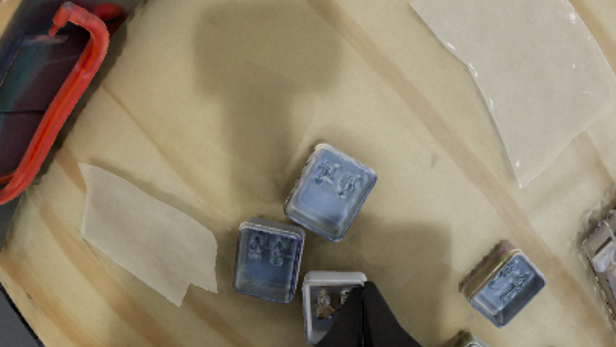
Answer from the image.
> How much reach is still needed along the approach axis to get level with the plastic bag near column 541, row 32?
That'd be 2.6 centimetres.
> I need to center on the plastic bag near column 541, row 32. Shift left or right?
Going by the photo, right.
